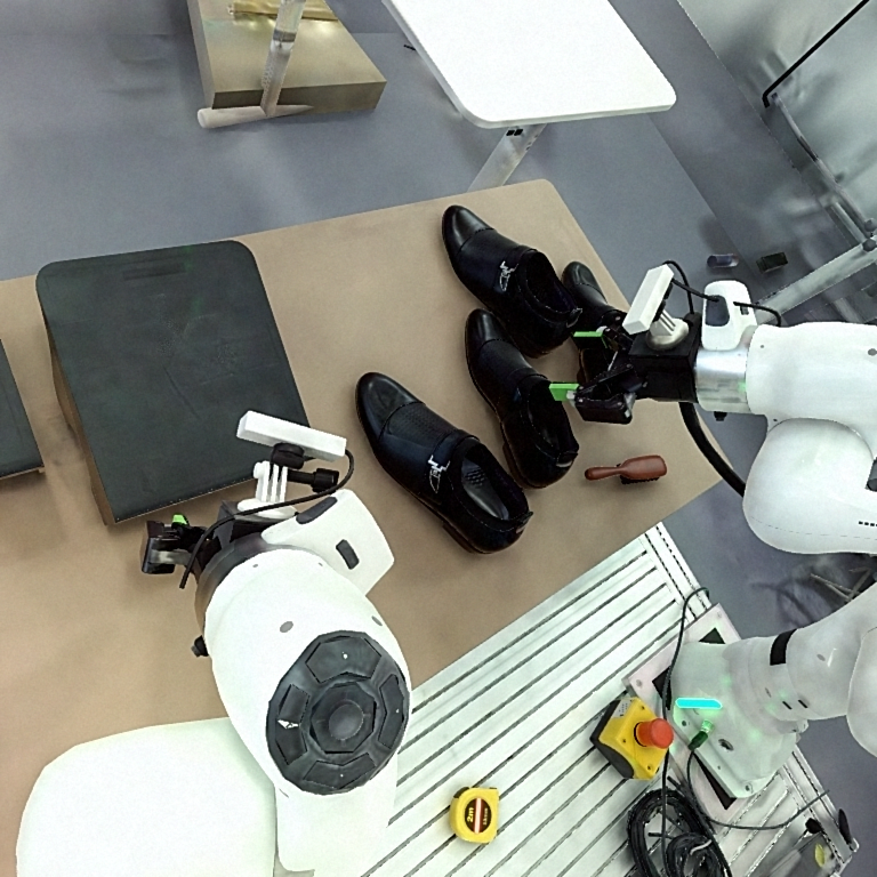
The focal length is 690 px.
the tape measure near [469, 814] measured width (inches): 2.4
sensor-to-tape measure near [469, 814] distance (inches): 32.9
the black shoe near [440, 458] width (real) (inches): 4.1
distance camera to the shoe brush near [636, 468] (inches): 38.9
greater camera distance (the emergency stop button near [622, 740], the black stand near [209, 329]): emergency stop button
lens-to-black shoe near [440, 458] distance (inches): 31.4
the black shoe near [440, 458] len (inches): 10.7
